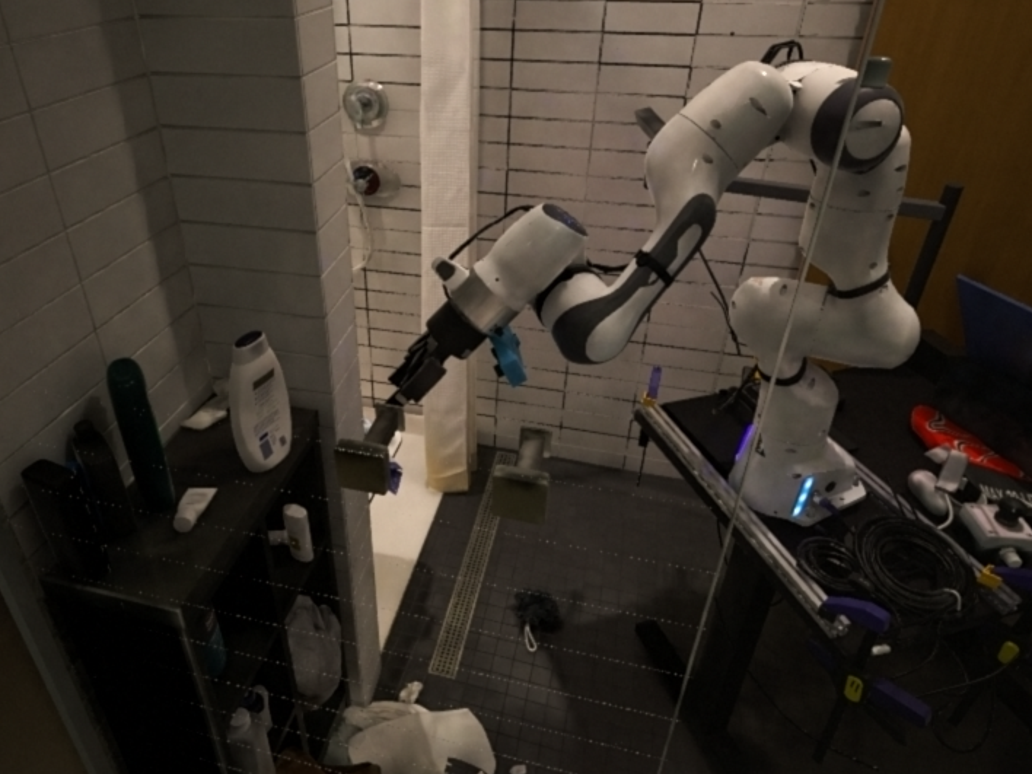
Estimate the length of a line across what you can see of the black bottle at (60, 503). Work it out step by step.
Physical size: about 15.9 cm
Edges: (42, 459), (89, 572)
Size in the image = sqrt((89 - 42)^2 + (572 - 459)^2) = 122 px
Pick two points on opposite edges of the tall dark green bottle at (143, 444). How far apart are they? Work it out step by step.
Physical size: about 21.1 cm
Edges: (118, 358), (160, 498)
Size in the image = sqrt((160 - 118)^2 + (498 - 358)^2) = 146 px
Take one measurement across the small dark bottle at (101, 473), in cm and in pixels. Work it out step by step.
Physical size: about 17.5 cm
Edges: (81, 420), (126, 536)
Size in the image = sqrt((126 - 81)^2 + (536 - 420)^2) = 124 px
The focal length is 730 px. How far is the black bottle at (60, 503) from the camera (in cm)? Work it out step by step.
Distance from the camera = focal length * physical size / size in the image = 730 * 15.9 / 122 = 95.1 cm
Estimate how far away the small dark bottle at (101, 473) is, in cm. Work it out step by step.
Distance from the camera = focal length * physical size / size in the image = 730 * 17.5 / 124 = 103.0 cm
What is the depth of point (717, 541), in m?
2.242
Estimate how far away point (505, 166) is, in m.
2.088
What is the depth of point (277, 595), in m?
1.219
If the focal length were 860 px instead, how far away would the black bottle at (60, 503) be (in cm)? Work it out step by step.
Distance from the camera = focal length * physical size / size in the image = 860 * 15.9 / 122 = 112.1 cm
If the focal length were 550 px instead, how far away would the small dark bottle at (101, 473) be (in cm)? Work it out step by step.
Distance from the camera = focal length * physical size / size in the image = 550 * 17.5 / 124 = 77.6 cm
